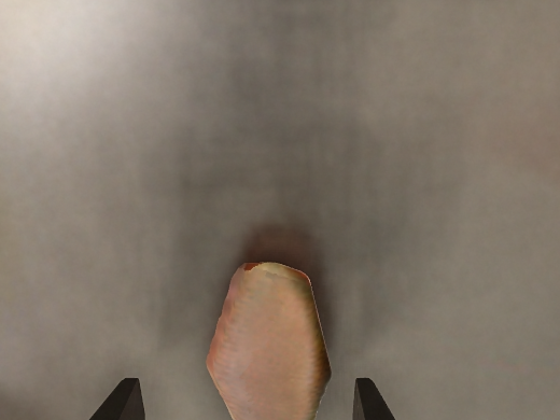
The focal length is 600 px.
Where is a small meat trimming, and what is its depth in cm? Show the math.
Position in the image: (278, 377)
Edge pixels: (213, 336), (331, 374)
Size in the image = sqrt((331 - 213)^2 + (374 - 336)^2) = 124 px
Real size: about 2.7 cm
Depth = focal length * real size / size in the image = 600 * 2.7 / 124 = 13.1 cm
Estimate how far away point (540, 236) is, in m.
0.120
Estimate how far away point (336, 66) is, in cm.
10.3
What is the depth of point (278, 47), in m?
0.102
